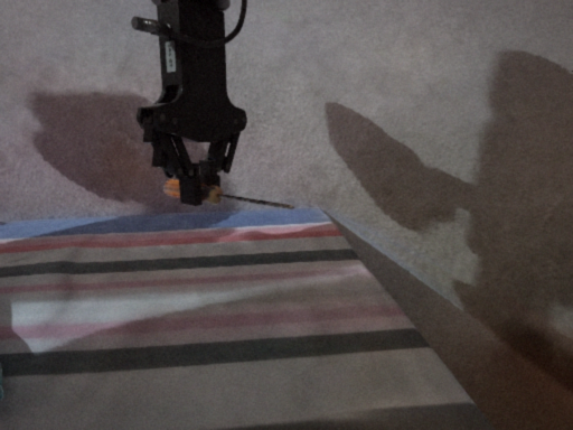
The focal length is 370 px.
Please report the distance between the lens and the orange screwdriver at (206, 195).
roughly 289 millimeters
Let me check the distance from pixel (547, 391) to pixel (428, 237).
roughly 325 millimeters
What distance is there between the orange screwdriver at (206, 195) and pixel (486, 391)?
roughly 541 millimeters
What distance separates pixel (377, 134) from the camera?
roughly 475 millimeters
